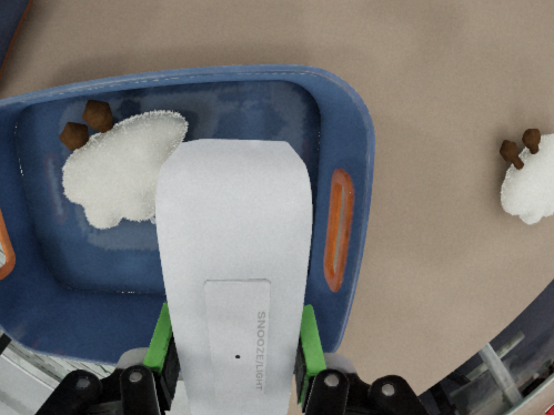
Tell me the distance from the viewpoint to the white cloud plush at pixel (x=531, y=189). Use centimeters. 23.5 centimeters
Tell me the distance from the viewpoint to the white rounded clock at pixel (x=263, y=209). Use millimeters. 91 millimeters
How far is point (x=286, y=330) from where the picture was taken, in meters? 0.107 meters
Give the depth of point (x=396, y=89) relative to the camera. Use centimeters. 23.3 centimeters
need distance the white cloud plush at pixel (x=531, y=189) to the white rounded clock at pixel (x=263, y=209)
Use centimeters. 28.3 centimeters
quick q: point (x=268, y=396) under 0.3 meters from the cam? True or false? true
